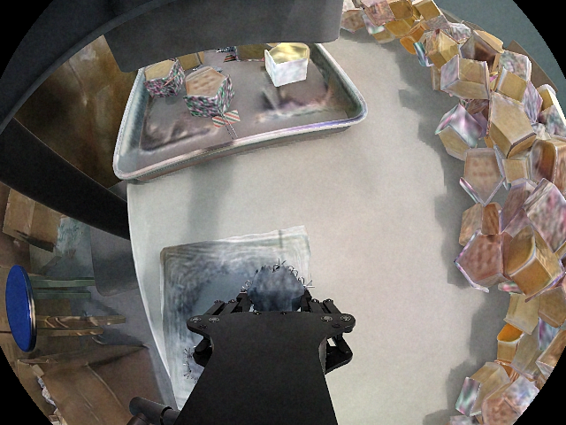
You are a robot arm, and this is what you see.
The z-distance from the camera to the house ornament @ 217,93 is 0.236 meters.
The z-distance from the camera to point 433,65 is 0.292 meters.
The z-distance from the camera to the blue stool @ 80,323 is 0.517 meters.
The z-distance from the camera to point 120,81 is 0.525 meters.
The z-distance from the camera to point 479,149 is 0.195 meters.
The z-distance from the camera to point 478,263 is 0.173 meters.
